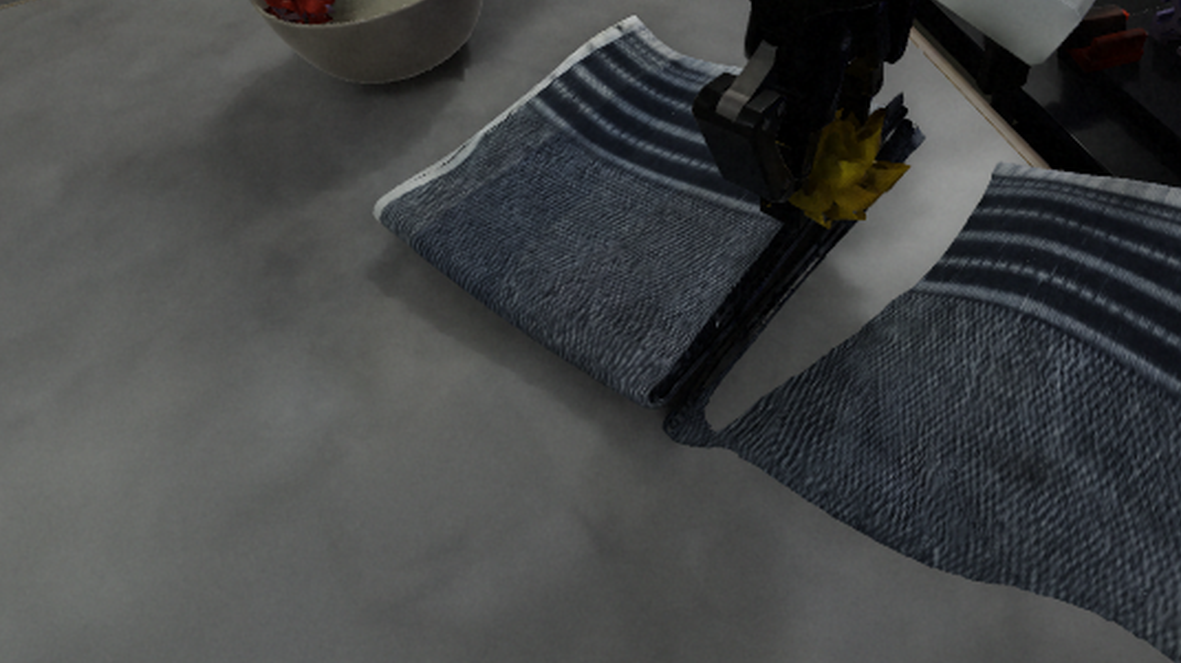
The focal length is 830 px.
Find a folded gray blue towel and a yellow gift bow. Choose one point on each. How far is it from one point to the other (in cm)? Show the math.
Folded gray blue towel: at (1124, 461), depth ≈ 32.3 cm
Yellow gift bow: at (836, 168), depth ≈ 36.3 cm
Difference across the image ≈ 15.6 cm
Depth difference = 36.3 - 32.3 = 4.0 cm
Total distance = sqrt(difference across the image^2 + depth difference^2) = sqrt(15.6^2 + 4.0^2) = 16.1 cm
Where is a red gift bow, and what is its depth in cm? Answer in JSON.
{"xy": [302, 1], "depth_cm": 52.1}
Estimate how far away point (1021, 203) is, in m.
0.415
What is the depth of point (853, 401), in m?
0.360
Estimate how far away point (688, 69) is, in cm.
52.0
